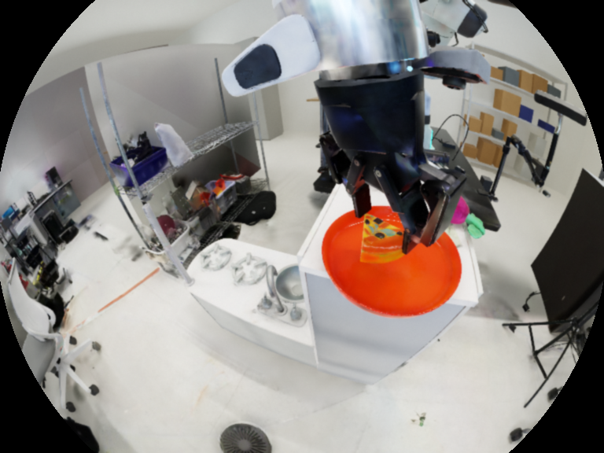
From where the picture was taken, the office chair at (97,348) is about 76 cm away.
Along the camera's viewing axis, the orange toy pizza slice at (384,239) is 21 cm out.
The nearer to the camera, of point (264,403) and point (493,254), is point (264,403).
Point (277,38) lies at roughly 8 cm from the camera.
